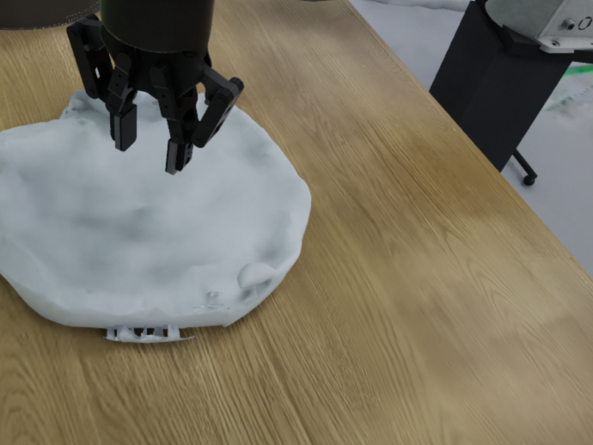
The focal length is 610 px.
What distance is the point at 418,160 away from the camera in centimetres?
72.0

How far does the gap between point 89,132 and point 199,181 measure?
0.369 ft

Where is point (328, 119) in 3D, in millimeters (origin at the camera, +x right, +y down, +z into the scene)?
(39, -123, 734)

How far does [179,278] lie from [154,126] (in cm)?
20.7

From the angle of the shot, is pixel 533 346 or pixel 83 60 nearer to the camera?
pixel 83 60

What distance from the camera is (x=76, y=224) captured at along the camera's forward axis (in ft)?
1.64

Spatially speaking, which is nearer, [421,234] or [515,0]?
[421,234]

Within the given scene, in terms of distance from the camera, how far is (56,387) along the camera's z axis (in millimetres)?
449

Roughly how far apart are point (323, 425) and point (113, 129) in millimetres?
292

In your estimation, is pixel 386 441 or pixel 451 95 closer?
pixel 386 441

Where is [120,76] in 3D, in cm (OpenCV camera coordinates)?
(-12.9, -10.7, 45.0)

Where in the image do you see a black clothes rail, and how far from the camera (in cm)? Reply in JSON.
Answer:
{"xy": [519, 157], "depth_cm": 191.0}

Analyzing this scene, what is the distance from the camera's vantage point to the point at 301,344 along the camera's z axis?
1.702 feet

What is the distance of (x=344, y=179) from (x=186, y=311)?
26.8 centimetres

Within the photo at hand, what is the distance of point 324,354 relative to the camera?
0.52m

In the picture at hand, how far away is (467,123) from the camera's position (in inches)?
42.14

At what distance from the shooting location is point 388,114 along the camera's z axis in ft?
2.52

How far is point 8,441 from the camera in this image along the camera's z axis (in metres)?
0.42
